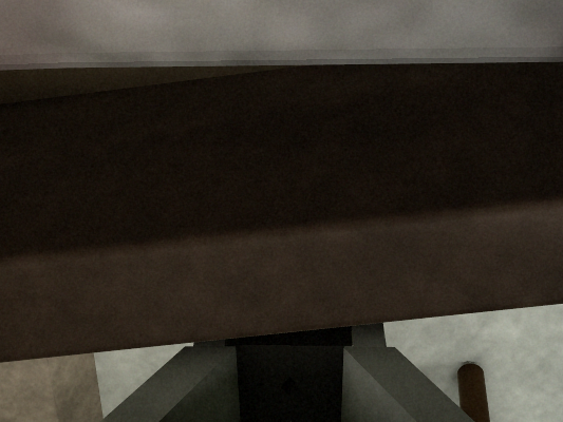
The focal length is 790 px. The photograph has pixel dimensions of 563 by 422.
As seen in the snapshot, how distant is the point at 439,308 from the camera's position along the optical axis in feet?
0.359

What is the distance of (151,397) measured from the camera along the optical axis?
10.8cm

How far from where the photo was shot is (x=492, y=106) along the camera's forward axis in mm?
135

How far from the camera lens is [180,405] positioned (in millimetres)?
108

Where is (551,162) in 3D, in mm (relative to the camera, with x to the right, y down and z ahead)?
(39, -7, 113)

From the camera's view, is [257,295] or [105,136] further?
[105,136]

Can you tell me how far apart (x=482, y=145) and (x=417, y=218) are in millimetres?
24

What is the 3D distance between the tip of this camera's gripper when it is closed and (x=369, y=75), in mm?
53

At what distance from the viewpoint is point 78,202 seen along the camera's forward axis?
0.122m

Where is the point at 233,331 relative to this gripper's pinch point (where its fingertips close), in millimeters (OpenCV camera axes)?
(-9, 0, -26)

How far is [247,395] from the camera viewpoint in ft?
0.405

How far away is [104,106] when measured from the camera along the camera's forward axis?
168 mm

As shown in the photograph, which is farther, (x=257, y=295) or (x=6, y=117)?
(x=6, y=117)

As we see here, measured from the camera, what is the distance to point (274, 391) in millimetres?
123

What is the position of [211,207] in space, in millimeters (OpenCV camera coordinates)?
(-10, -1, 114)

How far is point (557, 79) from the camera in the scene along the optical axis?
0.469 feet

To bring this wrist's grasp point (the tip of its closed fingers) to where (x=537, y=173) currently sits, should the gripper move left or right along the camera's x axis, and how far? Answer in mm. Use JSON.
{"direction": "right", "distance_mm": 35}

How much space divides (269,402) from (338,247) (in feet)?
0.106

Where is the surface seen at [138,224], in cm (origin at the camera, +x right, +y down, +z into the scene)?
(-2.0, 0.2, 11.3)

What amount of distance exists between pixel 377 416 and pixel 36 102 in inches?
4.31

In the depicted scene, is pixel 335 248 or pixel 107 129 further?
pixel 107 129

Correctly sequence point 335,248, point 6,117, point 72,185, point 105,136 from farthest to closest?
point 6,117 → point 105,136 → point 72,185 → point 335,248

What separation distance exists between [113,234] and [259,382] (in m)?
0.033

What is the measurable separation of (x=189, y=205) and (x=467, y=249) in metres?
0.040

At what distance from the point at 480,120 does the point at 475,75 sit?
0.078ft

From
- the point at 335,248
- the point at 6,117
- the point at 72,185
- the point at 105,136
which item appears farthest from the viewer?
the point at 6,117

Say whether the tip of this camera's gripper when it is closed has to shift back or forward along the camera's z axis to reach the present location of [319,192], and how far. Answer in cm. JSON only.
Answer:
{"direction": "back", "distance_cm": 2.4}
